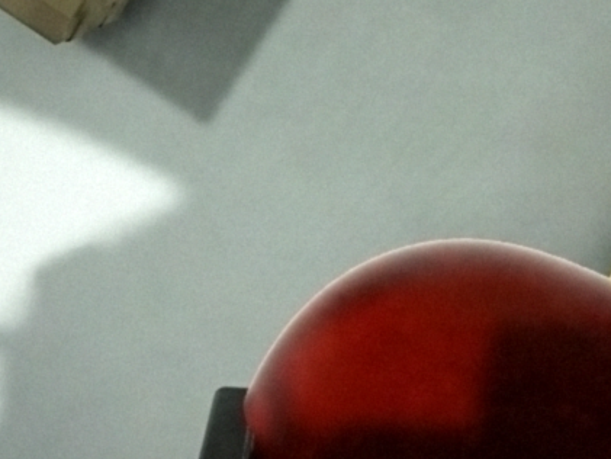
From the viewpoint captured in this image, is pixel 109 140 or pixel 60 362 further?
pixel 60 362

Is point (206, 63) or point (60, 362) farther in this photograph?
point (60, 362)

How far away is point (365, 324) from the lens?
13.5cm

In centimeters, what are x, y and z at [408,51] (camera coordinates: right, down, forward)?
(2.6, -4.5, 25.3)

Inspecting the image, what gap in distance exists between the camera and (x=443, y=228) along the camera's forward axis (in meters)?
0.267

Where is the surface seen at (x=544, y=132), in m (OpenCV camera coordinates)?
(0.062, -0.025, 0.258)

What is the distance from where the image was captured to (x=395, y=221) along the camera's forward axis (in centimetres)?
26.7

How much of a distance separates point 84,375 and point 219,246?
0.060 meters

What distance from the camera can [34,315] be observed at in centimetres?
28.3

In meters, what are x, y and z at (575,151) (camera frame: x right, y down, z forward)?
(0.070, -0.020, 0.259)

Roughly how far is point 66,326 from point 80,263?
0.068ft

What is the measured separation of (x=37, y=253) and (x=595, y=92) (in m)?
0.158

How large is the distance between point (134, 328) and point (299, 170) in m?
0.068

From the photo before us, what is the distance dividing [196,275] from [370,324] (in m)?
0.147

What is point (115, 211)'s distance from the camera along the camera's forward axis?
10.69 inches

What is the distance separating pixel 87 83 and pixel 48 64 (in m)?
0.012

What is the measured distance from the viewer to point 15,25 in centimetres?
25.7

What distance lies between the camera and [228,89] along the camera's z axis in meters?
0.259

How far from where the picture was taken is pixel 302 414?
132 mm

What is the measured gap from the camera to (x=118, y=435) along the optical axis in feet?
0.964
